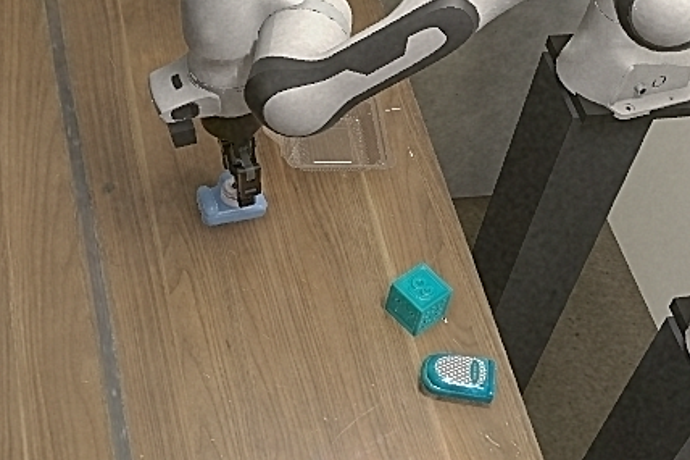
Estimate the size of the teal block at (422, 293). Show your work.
Real size ~ 7.6 cm
Edges: (396, 320), (439, 277)
Size in pixels = sqrt((439 - 396)**2 + (320 - 277)**2) = 61 px
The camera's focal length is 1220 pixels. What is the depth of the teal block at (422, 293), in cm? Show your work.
Depth = focal length * real size / size in pixels = 1220 * 7.6 / 61 = 152.0 cm
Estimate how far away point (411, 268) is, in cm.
155.3
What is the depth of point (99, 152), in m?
1.570
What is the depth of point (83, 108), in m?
1.611
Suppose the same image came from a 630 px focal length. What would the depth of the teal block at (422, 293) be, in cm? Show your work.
Depth = focal length * real size / size in pixels = 630 * 7.6 / 61 = 78.5 cm
